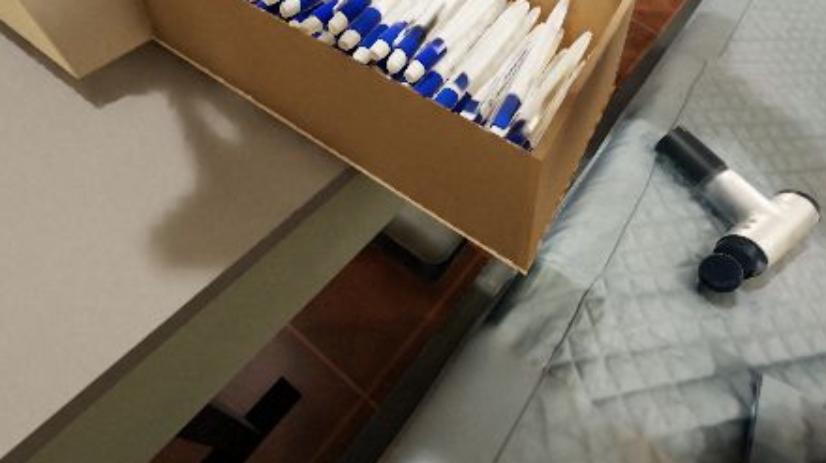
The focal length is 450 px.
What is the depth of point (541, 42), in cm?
26.0
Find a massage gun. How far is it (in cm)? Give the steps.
Pixel: (751, 231)
Edges: (664, 135), (775, 260)
Apparent size = sqrt((775 - 664)^2 + (260 - 135)^2) = 167 px
Real size ≈ 20.2 cm
Distance from the camera = focal length * real size / apparent size = 450 * 20.2 / 167 = 54.4 cm
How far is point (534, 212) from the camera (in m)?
0.196
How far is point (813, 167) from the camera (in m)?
0.695
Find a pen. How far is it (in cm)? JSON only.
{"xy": [440, 8], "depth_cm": 25.3}
